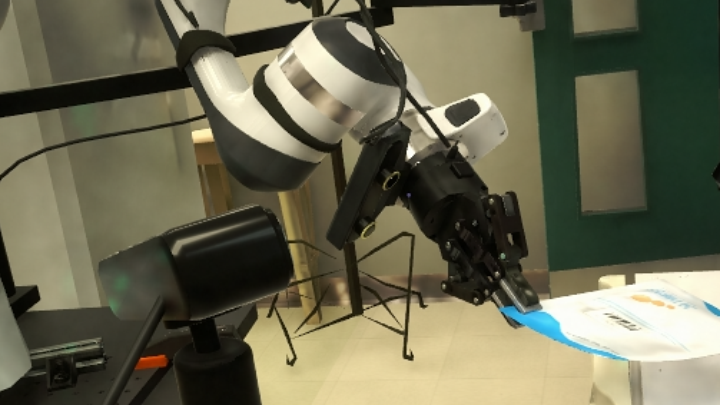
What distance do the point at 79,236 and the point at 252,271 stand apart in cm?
112.2

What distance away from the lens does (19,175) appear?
1348 millimetres

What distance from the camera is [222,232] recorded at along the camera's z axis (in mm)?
302

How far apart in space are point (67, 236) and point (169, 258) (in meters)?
1.116

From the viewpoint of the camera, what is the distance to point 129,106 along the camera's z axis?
151.9cm

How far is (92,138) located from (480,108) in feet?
1.582

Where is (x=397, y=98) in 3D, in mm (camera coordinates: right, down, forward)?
(35, -98, 960)

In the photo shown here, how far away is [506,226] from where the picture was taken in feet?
2.853

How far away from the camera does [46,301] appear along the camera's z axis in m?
1.395

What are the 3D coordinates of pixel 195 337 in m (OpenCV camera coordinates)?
(-0.061, 0.050, 0.382)

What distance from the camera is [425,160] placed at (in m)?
0.929

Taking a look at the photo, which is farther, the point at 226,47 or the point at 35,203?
the point at 35,203

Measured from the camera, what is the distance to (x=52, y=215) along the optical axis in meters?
1.354

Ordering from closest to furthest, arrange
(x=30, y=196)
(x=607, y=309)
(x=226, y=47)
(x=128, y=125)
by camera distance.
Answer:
(x=607, y=309) → (x=226, y=47) → (x=30, y=196) → (x=128, y=125)

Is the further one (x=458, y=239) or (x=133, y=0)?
(x=133, y=0)

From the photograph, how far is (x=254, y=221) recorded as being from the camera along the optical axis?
0.306 meters

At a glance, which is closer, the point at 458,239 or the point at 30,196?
the point at 458,239

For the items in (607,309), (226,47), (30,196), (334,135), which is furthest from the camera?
(30,196)

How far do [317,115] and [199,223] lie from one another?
0.619 metres

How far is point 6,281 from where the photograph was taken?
3.915 feet

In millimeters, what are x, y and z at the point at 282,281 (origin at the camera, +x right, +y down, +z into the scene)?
(-23, 24, 309)

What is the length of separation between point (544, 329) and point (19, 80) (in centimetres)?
79.4

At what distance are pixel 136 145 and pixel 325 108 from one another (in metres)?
0.688
